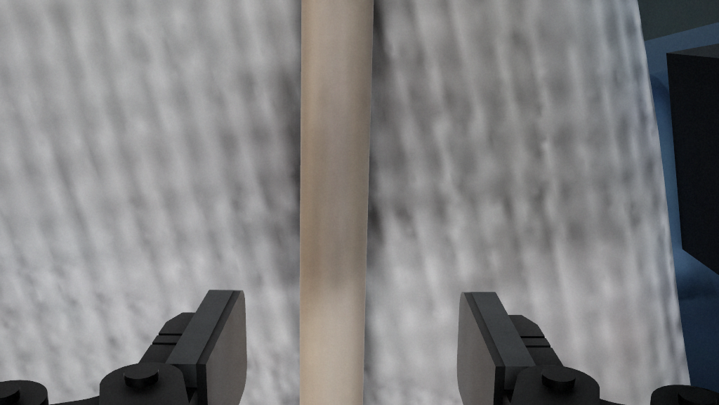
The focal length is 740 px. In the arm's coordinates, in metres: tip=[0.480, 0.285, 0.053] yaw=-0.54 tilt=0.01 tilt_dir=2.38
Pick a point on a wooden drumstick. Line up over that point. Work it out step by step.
Wooden drumstick: at (329, 46)
Going straight down, the gripper lands at: (353, 310)
Gap right in the picture: about -0.005 m
Gap up in the picture: about 0.060 m
Picture right, in the arm's axes = (cos(yaw), sin(yaw)) = (cos(-0.54), sin(-0.54)) = (0.858, -0.514)
Picture up, in the arm's axes = (-sin(yaw), cos(yaw)) = (0.514, 0.858)
Move = gap right * picture right + gap up * picture up = -0.005 * (0.858, -0.514) + 0.060 * (0.514, 0.858) = (0.027, 0.054) m
New position = tip + move = (0.480, 0.285) + (0.027, 0.054) = (0.507, 0.339) m
Distance to move = sqrt(0.027^2 + 0.054^2) = 0.060 m
Lined up before moving (within 0.02 m)? 0.060 >= 0.02, so no
